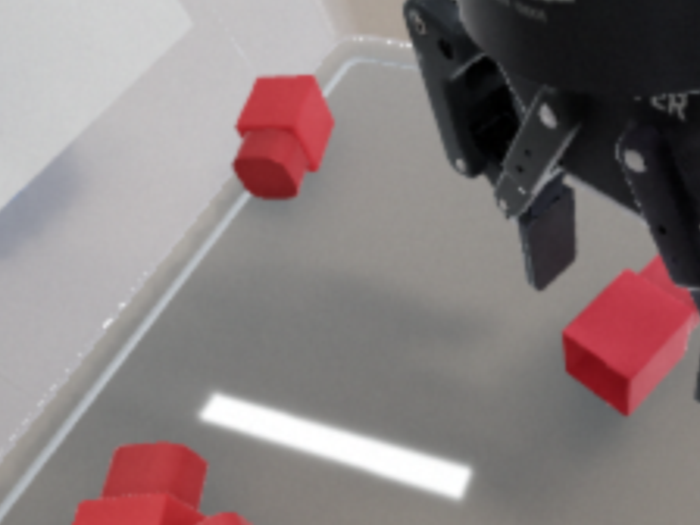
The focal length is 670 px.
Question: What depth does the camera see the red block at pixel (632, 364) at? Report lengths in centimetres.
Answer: 21.4

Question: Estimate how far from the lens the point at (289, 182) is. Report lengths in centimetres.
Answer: 35.1

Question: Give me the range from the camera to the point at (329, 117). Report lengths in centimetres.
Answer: 38.4

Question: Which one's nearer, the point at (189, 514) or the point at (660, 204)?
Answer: point at (660, 204)

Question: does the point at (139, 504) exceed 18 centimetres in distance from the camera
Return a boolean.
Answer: True

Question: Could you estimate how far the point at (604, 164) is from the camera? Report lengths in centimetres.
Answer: 15.8

